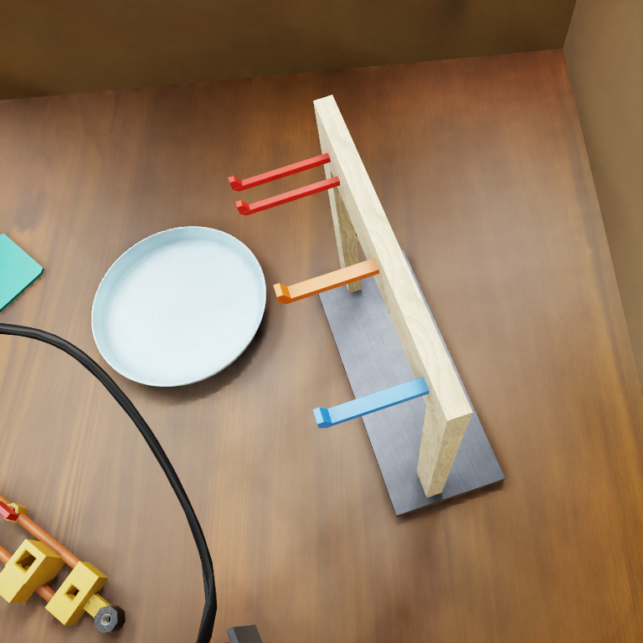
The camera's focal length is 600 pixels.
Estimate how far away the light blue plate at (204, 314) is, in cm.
61.3
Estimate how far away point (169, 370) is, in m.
0.609
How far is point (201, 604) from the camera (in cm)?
51.4
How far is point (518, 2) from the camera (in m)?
0.685
